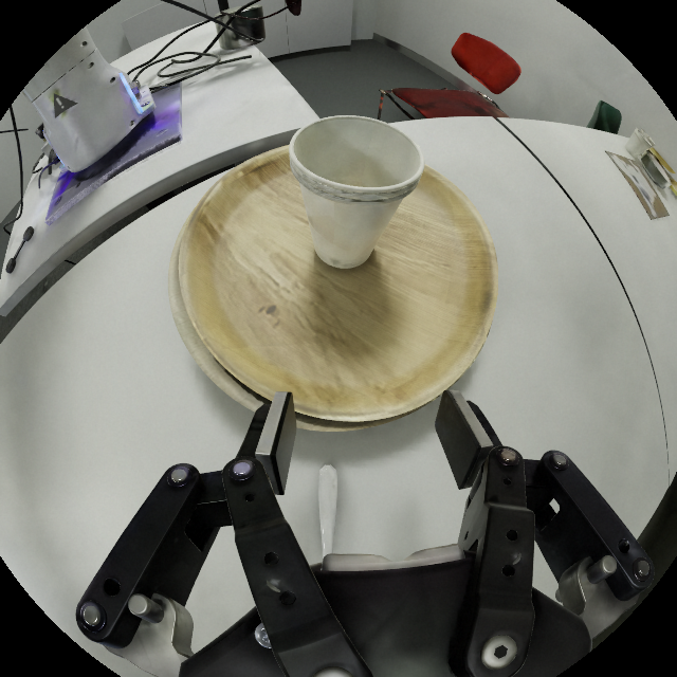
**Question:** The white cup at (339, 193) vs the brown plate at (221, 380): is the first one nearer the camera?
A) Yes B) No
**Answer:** A)

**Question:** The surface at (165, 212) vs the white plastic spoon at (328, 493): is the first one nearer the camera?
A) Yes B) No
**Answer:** B)

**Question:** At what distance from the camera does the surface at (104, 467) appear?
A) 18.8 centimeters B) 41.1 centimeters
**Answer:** A)

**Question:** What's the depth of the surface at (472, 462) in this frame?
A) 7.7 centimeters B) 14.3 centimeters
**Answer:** A)

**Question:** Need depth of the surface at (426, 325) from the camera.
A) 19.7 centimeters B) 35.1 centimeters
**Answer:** A)

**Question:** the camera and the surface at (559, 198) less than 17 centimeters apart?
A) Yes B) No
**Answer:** B)

